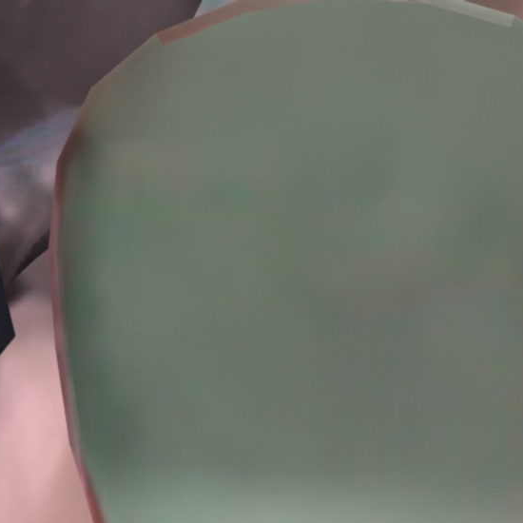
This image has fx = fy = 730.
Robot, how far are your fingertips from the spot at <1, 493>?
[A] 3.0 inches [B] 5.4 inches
[A] 3.0 inches
